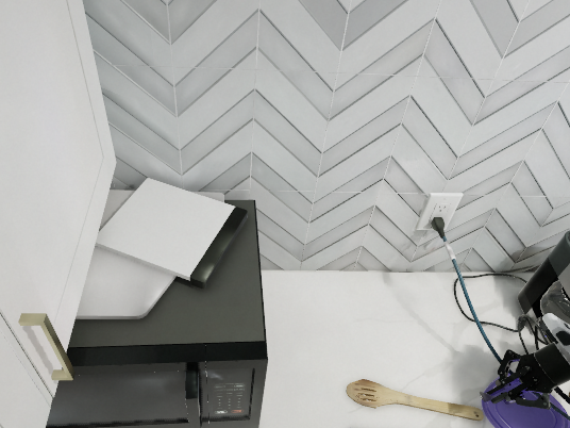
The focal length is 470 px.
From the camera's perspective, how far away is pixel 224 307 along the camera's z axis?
2.675 feet

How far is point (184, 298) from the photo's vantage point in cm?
82.0

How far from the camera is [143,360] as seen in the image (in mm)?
733

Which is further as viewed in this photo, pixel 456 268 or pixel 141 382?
pixel 456 268

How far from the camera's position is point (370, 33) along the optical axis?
828 millimetres

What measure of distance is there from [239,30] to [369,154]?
384mm

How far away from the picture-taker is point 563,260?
112.4 centimetres

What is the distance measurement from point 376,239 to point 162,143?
0.590 m

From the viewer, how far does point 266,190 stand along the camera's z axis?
42.30 inches

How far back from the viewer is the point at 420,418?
104.4 cm

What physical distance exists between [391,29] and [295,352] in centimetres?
73.1

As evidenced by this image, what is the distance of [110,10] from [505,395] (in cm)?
105.6

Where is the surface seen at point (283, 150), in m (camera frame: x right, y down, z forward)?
(-0.004, -0.133, 0.998)

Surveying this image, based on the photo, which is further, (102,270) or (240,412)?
(240,412)

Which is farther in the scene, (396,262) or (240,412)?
(396,262)

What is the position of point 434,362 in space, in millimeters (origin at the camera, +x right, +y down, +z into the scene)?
(357, 355, 1143)

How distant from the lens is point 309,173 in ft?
3.438
